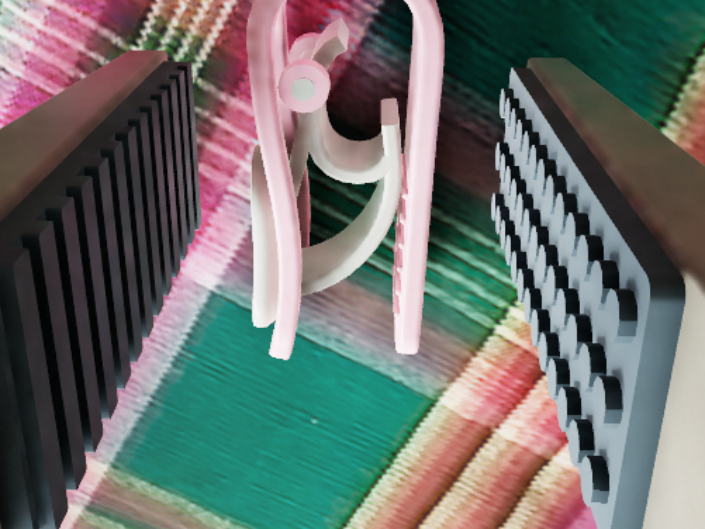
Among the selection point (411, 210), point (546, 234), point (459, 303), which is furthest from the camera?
point (459, 303)

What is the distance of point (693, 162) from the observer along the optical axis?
0.210 ft

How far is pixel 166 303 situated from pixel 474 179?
0.157 feet

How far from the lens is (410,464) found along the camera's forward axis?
142 millimetres

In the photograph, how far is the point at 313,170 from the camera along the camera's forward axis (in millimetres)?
119

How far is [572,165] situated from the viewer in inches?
2.64

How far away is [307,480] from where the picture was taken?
0.14 meters

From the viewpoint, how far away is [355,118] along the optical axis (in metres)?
0.12

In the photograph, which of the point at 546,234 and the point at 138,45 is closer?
the point at 546,234

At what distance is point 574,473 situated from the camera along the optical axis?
141mm

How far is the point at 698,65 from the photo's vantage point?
0.11m

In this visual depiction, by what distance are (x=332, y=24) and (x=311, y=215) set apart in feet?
0.09

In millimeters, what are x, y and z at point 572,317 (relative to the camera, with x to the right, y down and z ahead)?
(15, 4, 62)

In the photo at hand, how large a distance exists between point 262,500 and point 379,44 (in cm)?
7.6

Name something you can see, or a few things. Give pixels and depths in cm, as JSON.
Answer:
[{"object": "pink clip", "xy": [275, 220], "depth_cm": 10.1}]

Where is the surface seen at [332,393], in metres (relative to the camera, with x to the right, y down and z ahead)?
(-0.003, 0.020, 0.136)

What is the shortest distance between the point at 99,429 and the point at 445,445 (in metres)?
0.08
